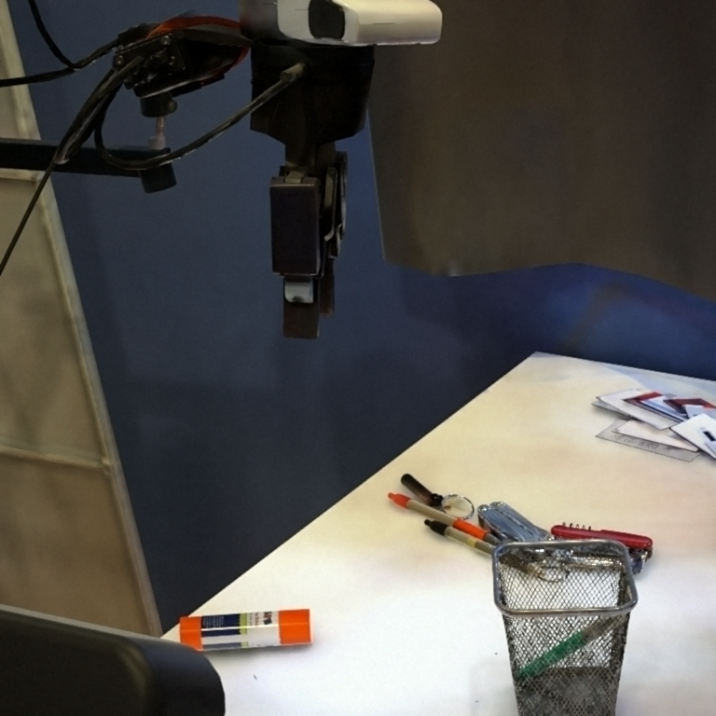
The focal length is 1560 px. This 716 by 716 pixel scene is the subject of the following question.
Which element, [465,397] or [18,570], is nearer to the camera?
[465,397]

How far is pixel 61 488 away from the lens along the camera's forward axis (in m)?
2.031

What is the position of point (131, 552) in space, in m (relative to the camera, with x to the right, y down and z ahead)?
(-0.288, 0.248, 1.990)

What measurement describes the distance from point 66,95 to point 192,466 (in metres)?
0.529

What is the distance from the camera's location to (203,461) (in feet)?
7.028

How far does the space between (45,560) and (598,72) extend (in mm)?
1027

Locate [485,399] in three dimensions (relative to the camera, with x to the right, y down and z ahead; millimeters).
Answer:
(136, 44, 1670)

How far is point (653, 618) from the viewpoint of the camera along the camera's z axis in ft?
4.096

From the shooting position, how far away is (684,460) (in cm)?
150.2

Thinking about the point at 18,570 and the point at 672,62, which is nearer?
the point at 672,62

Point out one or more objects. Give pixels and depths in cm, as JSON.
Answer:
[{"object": "grey mesh pen cup", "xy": [550, 701], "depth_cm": 110.0}, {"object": "white card", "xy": [693, 427], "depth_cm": 154.4}]

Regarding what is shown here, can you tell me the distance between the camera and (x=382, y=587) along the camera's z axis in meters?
1.320

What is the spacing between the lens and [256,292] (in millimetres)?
1984

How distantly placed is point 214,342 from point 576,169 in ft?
2.022

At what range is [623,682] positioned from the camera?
1.169m

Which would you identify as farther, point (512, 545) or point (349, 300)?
point (349, 300)

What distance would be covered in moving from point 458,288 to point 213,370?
412 millimetres

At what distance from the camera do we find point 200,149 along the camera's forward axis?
1.950 meters
